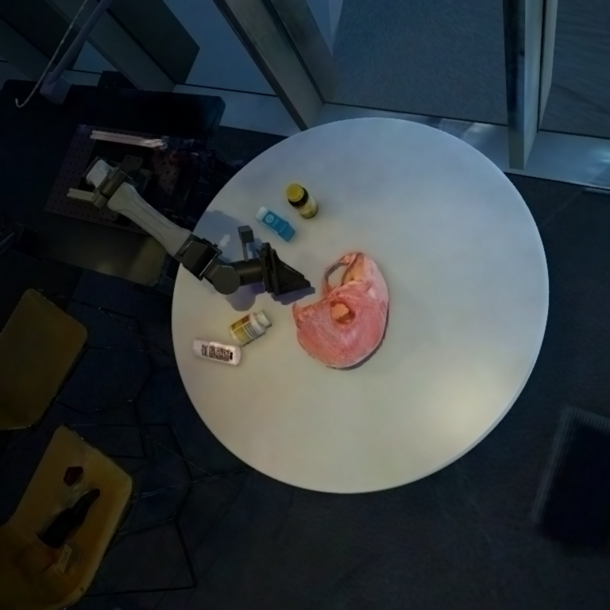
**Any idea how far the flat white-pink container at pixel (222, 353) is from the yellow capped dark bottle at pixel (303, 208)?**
1.3 feet

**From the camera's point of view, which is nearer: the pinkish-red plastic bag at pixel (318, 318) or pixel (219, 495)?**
the pinkish-red plastic bag at pixel (318, 318)

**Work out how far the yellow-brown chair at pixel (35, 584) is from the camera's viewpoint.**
5.5 feet

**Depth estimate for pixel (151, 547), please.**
8.0 feet

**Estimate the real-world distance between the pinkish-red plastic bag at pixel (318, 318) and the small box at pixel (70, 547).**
4.2 feet

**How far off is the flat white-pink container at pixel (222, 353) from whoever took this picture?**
4.2 feet

